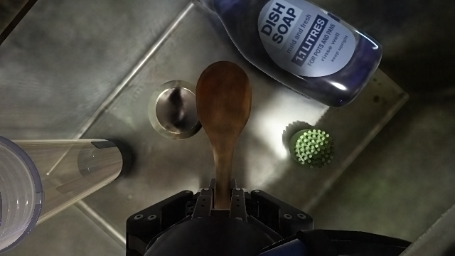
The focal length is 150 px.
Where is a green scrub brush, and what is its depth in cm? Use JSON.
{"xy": [311, 142], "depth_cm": 22.9}
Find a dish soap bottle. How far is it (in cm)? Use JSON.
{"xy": [305, 44], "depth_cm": 19.6}
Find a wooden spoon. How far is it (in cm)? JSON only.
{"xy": [232, 88], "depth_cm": 18.2}
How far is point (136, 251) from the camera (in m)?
0.099
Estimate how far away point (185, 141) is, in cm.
26.2
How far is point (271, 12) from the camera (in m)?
0.195
